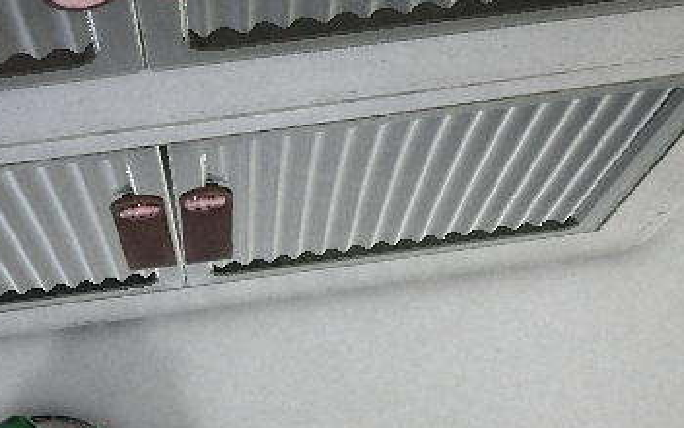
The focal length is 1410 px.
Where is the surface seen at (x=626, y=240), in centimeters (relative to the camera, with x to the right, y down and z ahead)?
(13.9, 1.3, 70.4)

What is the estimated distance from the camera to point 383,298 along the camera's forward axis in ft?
2.334

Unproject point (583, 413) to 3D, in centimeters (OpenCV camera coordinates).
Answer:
(11.7, 9.7, 70.2)

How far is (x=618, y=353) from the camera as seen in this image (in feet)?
2.335

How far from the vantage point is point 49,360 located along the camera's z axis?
2.268ft

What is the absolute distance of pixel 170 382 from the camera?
2.272 ft

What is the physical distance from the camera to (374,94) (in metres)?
0.451

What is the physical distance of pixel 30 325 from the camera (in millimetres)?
681

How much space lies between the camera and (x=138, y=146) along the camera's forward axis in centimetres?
46.0

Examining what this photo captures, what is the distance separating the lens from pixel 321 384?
0.697m

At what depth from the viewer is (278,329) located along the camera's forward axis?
70.4 centimetres

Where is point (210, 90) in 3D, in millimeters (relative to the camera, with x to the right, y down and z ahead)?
(-40, -37, 425)
